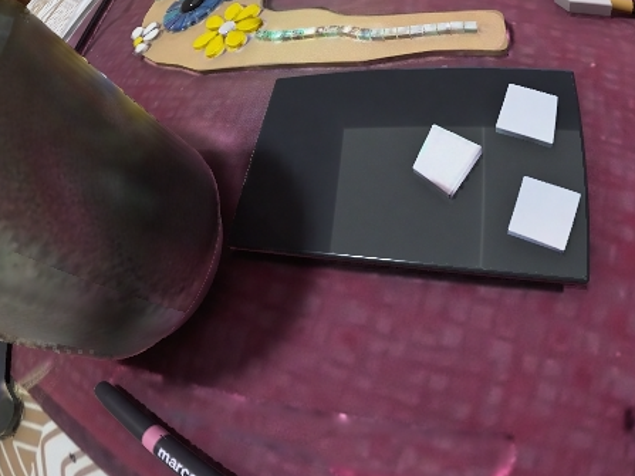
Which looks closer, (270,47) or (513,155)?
(513,155)

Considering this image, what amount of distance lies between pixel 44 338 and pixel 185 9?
211 mm

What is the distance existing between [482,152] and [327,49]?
0.284 ft

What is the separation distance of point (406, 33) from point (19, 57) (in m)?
0.14

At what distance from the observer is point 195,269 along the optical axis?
12.7 centimetres

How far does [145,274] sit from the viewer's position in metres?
0.11

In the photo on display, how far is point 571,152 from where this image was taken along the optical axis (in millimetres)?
115

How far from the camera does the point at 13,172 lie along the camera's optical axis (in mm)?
70

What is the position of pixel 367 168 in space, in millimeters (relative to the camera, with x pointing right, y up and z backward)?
(17, 24, -139)

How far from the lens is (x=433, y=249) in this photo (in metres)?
0.12

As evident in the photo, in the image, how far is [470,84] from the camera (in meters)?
0.14

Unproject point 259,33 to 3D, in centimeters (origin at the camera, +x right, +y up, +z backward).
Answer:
(-2.8, 10.2, -18.8)

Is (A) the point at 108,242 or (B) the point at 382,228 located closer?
(A) the point at 108,242

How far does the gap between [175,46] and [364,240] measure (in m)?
0.17

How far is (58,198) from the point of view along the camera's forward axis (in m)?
0.08

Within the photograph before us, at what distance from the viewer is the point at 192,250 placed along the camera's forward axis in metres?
0.12

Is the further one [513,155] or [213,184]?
[213,184]
